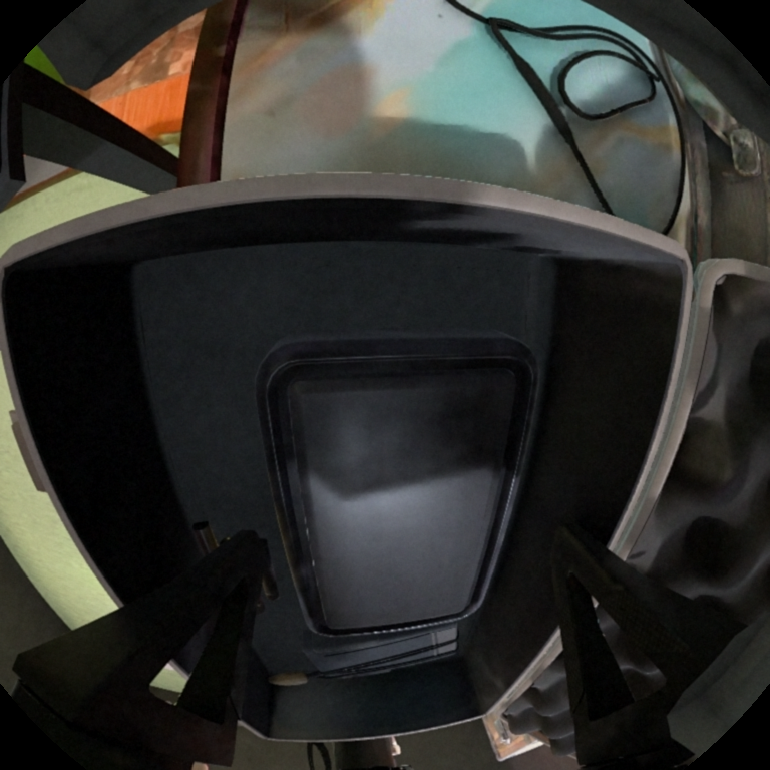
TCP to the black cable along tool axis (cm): 6.7
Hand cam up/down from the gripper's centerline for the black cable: up
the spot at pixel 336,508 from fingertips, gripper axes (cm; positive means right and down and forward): -2.3, -0.4, 1.3
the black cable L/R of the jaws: right
